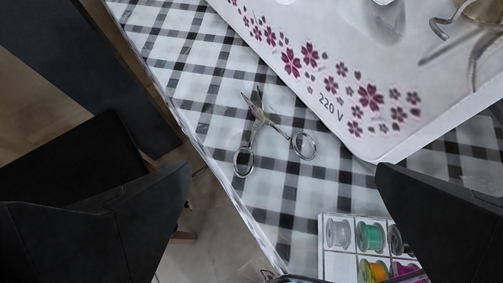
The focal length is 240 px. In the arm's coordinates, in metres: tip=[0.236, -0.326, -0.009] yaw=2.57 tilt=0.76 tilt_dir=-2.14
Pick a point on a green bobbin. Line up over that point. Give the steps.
Green bobbin: at (376, 239)
Spot straight below the gripper: (273, 199)
Offset right in the image ~ 0.064 m
Offset up in the image ~ -0.027 m
Image right, in the arm's axes = (cos(yaw), sin(yaw)) = (cos(2.57), sin(2.57)) = (-0.841, 0.541)
Image up, in the arm's axes = (-sin(yaw), cos(yaw)) = (-0.541, -0.841)
Move = offset right * image right + offset up * image up = 0.064 * (-0.841, 0.541) + (-0.027) * (-0.541, -0.841) = (-0.039, 0.057) m
New position = tip + move = (0.236, -0.326) + (-0.039, 0.057) = (0.197, -0.269) m
Distance to move = sqrt((-0.039)**2 + 0.057**2) = 0.069 m
Lined up already (within 0.02 m)? 0.069 >= 0.02, so no
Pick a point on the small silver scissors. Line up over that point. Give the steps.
Small silver scissors: at (259, 112)
Spot straight below the gripper: (273, 199)
Offset right in the image ~ -0.011 m
Offset up in the image ~ 0.075 m
Image right, in the arm's axes = (cos(yaw), sin(yaw)) = (cos(2.57), sin(2.57)) = (-0.841, 0.541)
Image up, in the arm's axes = (-sin(yaw), cos(yaw)) = (-0.541, -0.841)
Move = offset right * image right + offset up * image up = -0.011 * (-0.841, 0.541) + 0.075 * (-0.541, -0.841) = (-0.031, -0.069) m
New position = tip + move = (0.236, -0.326) + (-0.031, -0.069) = (0.205, -0.395) m
Distance to move = sqrt((-0.031)**2 + (-0.069)**2) = 0.076 m
Lined up already (within 0.02 m)? 0.076 >= 0.02, so no
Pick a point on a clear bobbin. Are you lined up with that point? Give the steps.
Clear bobbin: at (340, 231)
Spot straight below the gripper: (273, 199)
Offset right in the image ~ 0.042 m
Offset up in the image ~ -0.023 m
Image right, in the arm's axes = (cos(yaw), sin(yaw)) = (cos(2.57), sin(2.57)) = (-0.841, 0.541)
Image up, in the arm's axes = (-sin(yaw), cos(yaw)) = (-0.541, -0.841)
Move = offset right * image right + offset up * image up = 0.042 * (-0.841, 0.541) + (-0.023) * (-0.541, -0.841) = (-0.023, 0.042) m
New position = tip + move = (0.236, -0.326) + (-0.023, 0.042) = (0.213, -0.284) m
Distance to move = sqrt((-0.023)**2 + 0.042**2) = 0.048 m
Lined up (within 0.02 m)? 0.048 >= 0.02, so no
